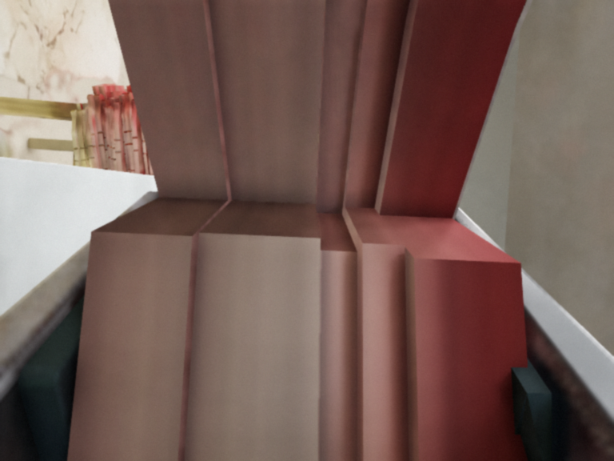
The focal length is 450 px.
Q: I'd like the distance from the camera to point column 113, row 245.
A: 4.0 centimeters
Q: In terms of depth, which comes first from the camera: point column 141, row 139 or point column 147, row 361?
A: point column 147, row 361
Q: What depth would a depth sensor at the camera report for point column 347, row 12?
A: 4.6 centimeters
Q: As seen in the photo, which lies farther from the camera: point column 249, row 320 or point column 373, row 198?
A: point column 373, row 198
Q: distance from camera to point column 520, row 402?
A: 3.7 centimeters
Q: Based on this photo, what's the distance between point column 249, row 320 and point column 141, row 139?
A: 105.8 centimeters
